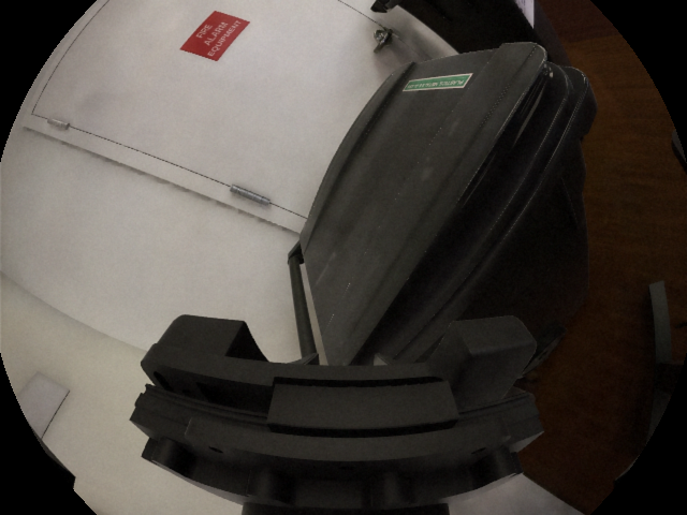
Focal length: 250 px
Check if the spot at (150, 114) is closer to camera than the spot at (452, 68). Return a boolean.

False

please estimate depth for the spot at (289, 514)

2.8cm.

Between the spot at (161, 384) and the spot at (250, 222), which is nearer the lens?

The spot at (161, 384).

The spot at (551, 399) is how far from the camera?

56.9cm.

